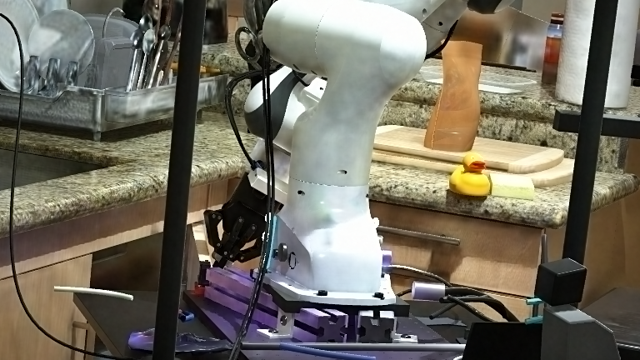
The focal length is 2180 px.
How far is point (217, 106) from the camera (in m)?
4.237
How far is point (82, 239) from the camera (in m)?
3.270
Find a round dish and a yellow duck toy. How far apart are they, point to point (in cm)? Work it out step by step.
Round dish: at (47, 34), depth ≈ 385.6 cm
Yellow duck toy: at (466, 178), depth ≈ 352.5 cm
Offset across the image ≈ 76.2 cm
Depth offset = 385.6 - 352.5 = 33.1 cm
Total distance = √(offset across the image² + depth offset²) = √(76.2² + 33.1²) = 83.1 cm
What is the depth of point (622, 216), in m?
4.053
